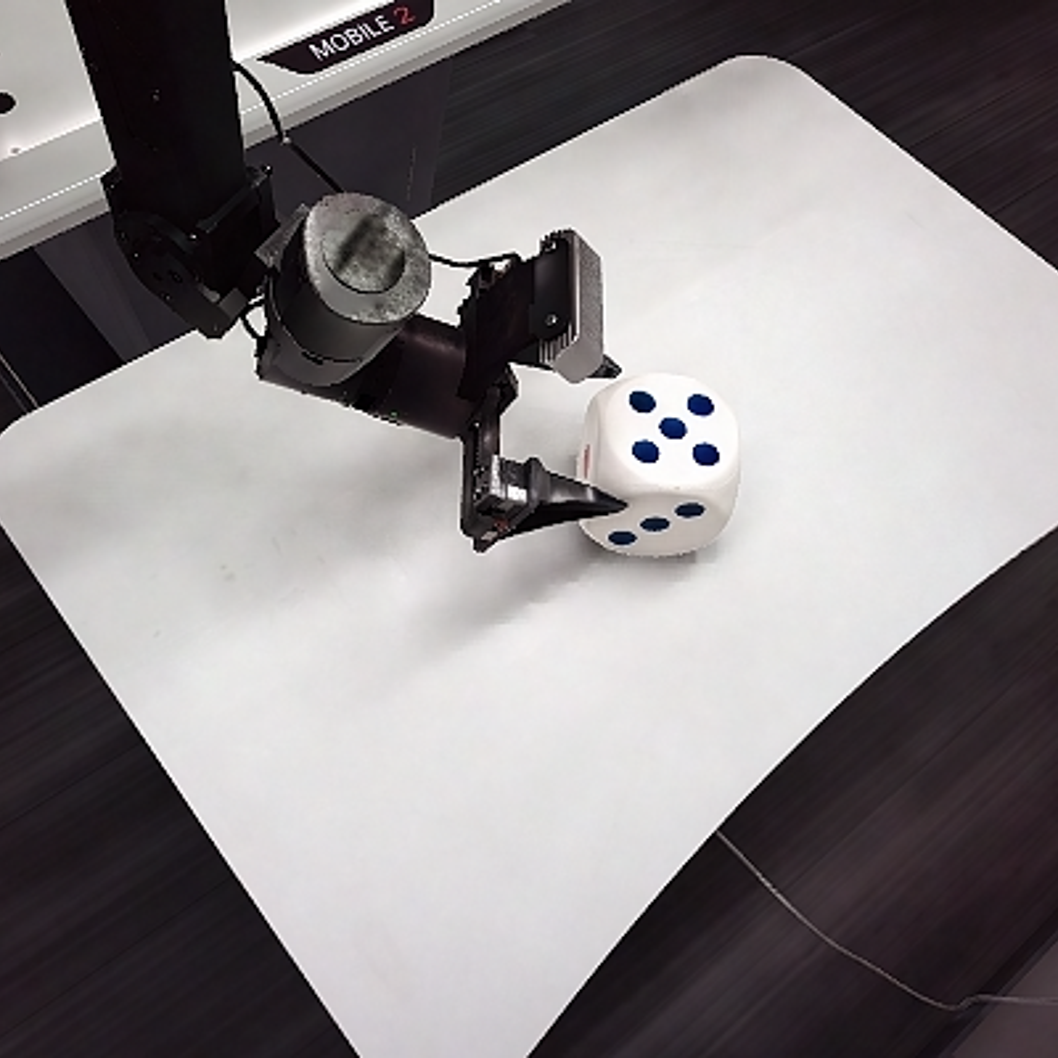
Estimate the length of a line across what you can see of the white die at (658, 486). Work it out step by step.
True size ~ 10.7 cm
Edges: (658, 373), (658, 554)
Size in pixels = 554 - 373 = 181 px
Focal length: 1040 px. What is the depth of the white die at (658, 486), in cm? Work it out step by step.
Depth = focal length * true size / size in pixels = 1040 * 10.7 / 181 = 61.5 cm
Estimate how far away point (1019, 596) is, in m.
1.420
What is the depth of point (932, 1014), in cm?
114.8
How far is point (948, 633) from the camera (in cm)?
138.1
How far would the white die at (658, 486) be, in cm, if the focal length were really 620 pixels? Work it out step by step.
Depth = focal length * true size / size in pixels = 620 * 10.7 / 181 = 36.7 cm
